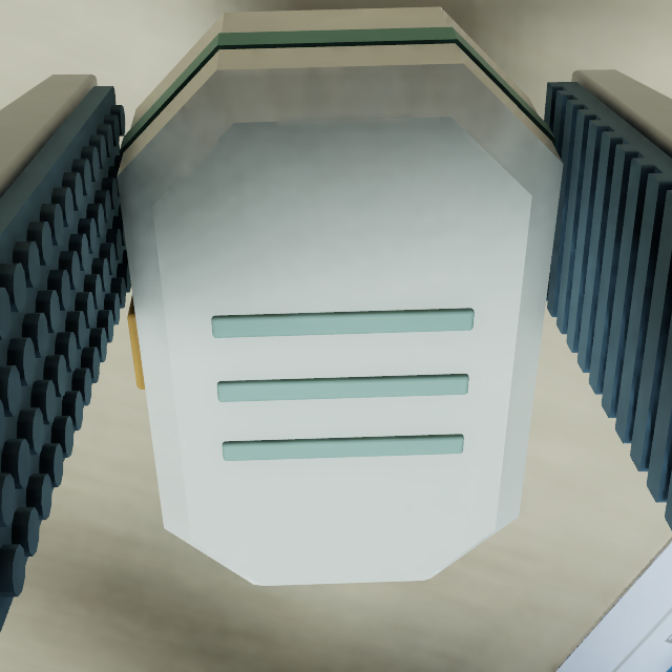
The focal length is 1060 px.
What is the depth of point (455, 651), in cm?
28.1
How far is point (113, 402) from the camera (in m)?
0.231
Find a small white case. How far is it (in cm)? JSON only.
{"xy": [397, 436], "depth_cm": 11.3}
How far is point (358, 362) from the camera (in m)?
0.107
